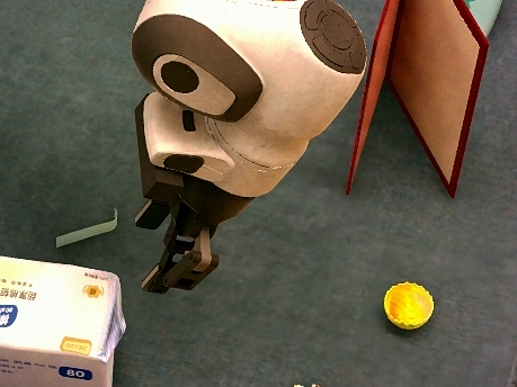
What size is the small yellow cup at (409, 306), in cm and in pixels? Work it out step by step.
True size: about 4.7 cm
Opposite edges: (384, 306), (433, 306)
Apparent size = 433 - 384 = 49 px
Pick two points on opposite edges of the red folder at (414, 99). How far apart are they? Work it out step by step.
True size: about 11.0 cm
Opposite edges: (363, 90), (474, 111)
Apparent size = sqrt((474 - 363)^2 + (111 - 90)^2) = 113 px
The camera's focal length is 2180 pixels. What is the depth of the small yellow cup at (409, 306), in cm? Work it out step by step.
Distance = focal length * true size / apparent size = 2180 * 4.7 / 49 = 209.1 cm
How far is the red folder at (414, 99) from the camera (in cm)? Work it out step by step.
Distance = focal length * true size / apparent size = 2180 * 11.0 / 113 = 212.2 cm
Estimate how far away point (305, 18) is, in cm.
170.5
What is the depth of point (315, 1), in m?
1.722
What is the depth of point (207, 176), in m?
1.802
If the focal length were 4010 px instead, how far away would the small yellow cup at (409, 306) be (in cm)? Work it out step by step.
Distance = focal length * true size / apparent size = 4010 * 4.7 / 49 = 384.6 cm
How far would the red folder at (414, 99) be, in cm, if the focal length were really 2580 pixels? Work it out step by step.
Distance = focal length * true size / apparent size = 2580 * 11.0 / 113 = 251.2 cm
